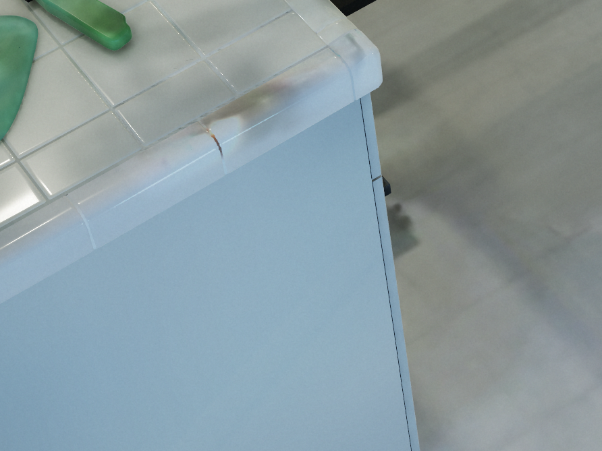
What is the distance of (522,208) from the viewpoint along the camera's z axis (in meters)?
3.10

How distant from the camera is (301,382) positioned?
2427 mm

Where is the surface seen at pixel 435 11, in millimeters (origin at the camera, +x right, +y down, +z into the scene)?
(225, -358, 3374)

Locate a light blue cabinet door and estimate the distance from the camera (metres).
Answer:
(397,330), 2.475 metres

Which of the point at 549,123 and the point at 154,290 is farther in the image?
the point at 549,123

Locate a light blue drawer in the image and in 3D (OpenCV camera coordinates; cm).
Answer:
(374, 152), at (8.1, -8.0, 221.3)

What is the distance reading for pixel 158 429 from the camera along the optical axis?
91.40 inches

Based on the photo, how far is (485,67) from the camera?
3.28 meters

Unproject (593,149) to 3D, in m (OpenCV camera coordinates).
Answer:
(0.456, -0.118, 3.150)

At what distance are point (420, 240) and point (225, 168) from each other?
1.05 m

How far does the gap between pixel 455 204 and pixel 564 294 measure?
24.1 centimetres

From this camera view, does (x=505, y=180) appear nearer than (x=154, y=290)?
No

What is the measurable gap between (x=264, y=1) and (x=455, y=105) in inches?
44.48

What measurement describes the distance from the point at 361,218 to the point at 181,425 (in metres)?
0.32

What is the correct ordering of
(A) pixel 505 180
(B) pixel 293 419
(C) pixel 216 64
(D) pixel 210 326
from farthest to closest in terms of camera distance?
(A) pixel 505 180, (B) pixel 293 419, (D) pixel 210 326, (C) pixel 216 64

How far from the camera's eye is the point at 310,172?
2.17 metres

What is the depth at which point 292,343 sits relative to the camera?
2362 mm

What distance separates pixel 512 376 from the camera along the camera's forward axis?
2909 millimetres

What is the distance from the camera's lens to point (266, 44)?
2.11m
